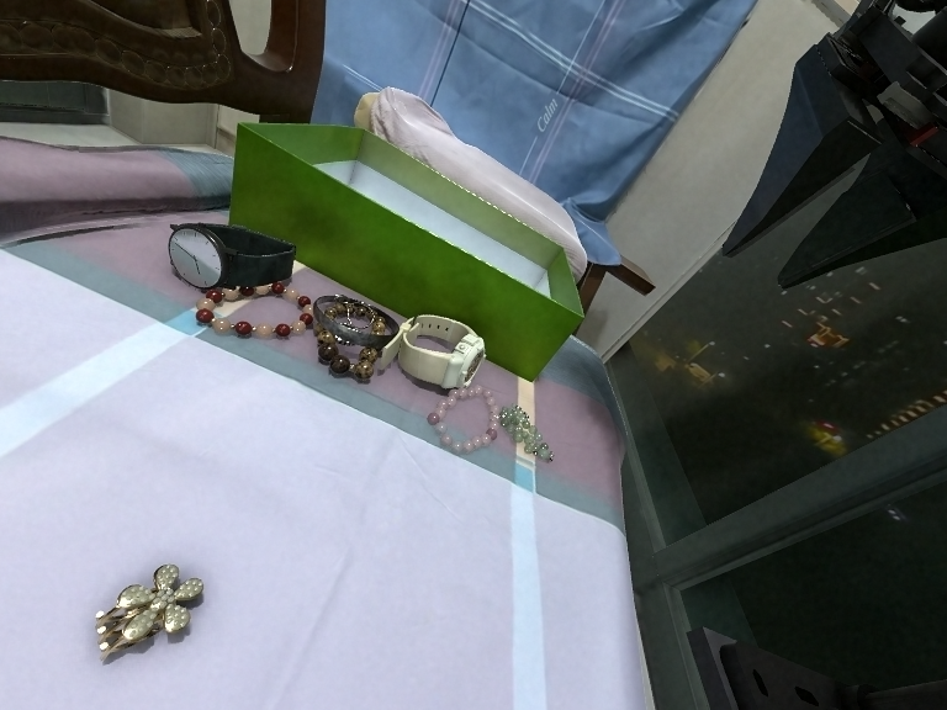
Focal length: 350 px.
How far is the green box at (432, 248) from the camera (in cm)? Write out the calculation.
Actual size ≈ 27.2 cm
Opposite edges: (235, 144), (578, 326)
Size in the image = sqrt((578 - 235)^2 + (326 - 144)^2) = 388 px
Distance = focal length * actual size / size in the image = 350 * 27.2 / 388 = 24.5 cm
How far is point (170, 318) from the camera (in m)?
0.183
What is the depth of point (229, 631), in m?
0.109
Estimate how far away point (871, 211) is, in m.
0.197
